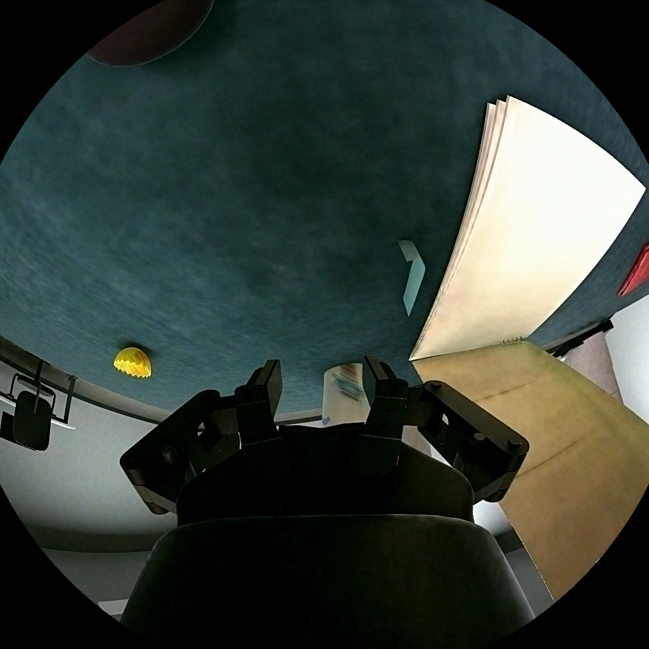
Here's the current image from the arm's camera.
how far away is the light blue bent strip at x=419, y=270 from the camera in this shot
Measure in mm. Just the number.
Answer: 155
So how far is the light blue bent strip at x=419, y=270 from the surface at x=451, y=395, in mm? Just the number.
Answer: 91
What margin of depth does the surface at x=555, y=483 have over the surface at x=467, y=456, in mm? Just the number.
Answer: 33
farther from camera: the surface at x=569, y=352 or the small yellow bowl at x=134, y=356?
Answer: surface at x=569, y=352
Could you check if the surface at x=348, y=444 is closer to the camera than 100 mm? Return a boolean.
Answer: true
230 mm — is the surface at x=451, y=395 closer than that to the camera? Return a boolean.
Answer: true
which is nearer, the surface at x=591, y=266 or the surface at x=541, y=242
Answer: surface at x=541, y=242
